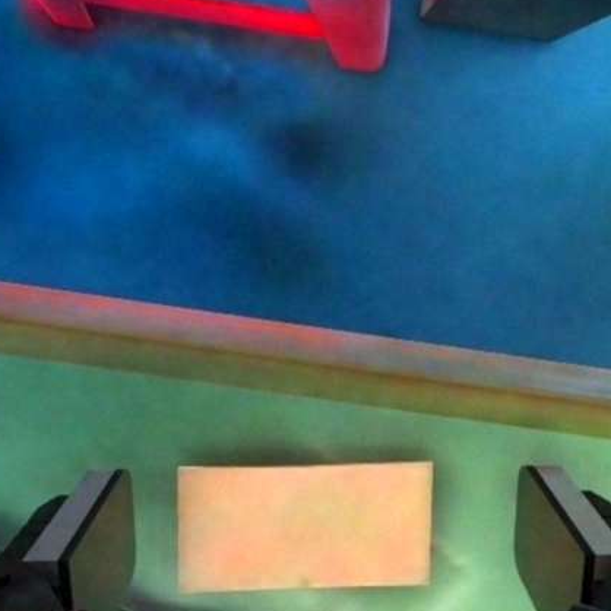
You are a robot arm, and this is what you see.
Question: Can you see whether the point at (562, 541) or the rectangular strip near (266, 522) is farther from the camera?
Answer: The rectangular strip near (266, 522).

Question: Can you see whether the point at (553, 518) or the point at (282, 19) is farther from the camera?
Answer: The point at (282, 19).

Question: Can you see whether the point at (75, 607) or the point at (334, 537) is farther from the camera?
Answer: The point at (334, 537).

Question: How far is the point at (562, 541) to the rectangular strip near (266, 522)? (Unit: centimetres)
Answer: 6.1 centimetres.

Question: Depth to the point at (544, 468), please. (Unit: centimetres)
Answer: 14.2 centimetres.

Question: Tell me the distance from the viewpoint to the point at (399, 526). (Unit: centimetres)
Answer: 15.8 centimetres.

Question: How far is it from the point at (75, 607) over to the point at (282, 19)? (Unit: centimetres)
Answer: 66.1 centimetres.

